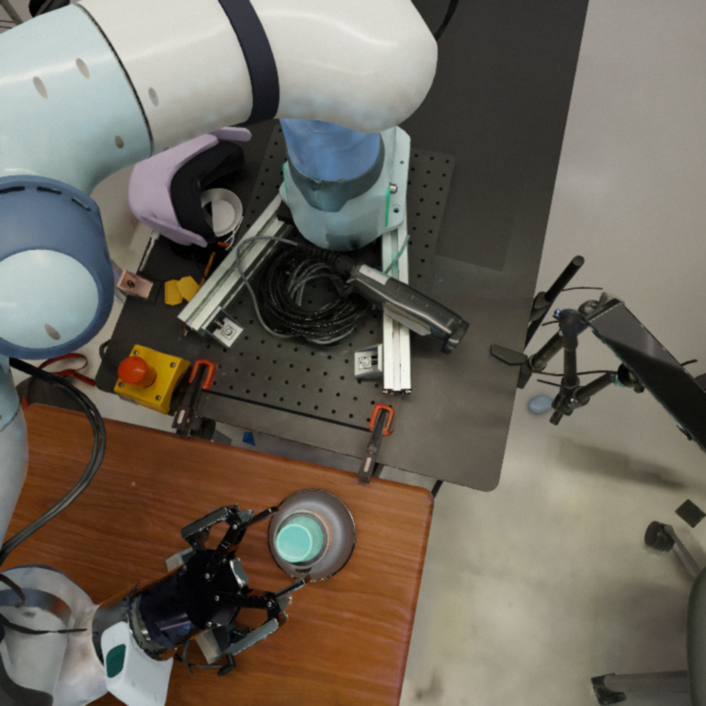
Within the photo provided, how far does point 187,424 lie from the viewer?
76.2 cm

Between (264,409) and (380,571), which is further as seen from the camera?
(264,409)

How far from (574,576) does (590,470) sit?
0.278m

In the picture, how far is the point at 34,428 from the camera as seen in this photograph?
79.2cm

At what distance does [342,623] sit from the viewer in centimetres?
71.2

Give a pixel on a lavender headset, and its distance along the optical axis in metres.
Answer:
(173, 177), 0.830 metres

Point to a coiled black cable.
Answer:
[271,271]

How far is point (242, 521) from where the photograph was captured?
59.9cm

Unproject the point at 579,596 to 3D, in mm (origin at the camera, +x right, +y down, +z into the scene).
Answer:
(577, 619, 1410)

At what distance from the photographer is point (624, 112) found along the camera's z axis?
178.5cm

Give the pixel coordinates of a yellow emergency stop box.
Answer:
(161,371)

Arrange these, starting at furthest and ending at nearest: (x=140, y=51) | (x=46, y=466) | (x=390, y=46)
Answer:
(x=46, y=466) > (x=390, y=46) > (x=140, y=51)

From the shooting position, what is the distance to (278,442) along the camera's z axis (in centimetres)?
153.6

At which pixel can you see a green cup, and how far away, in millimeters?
[305,540], 575 millimeters

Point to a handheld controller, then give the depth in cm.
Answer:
(444, 321), 73.3 cm

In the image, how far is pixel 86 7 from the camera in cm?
37.4

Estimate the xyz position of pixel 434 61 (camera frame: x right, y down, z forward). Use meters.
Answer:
(0.066, -0.237, 0.450)

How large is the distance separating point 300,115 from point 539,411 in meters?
1.247

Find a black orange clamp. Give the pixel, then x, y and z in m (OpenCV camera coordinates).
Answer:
(207,427), at (-0.222, 0.113, 0.843)

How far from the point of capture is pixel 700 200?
1694 mm

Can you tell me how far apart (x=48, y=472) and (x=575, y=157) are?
66.16 inches

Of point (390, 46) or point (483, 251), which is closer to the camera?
point (390, 46)

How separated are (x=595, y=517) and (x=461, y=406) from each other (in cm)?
89.9
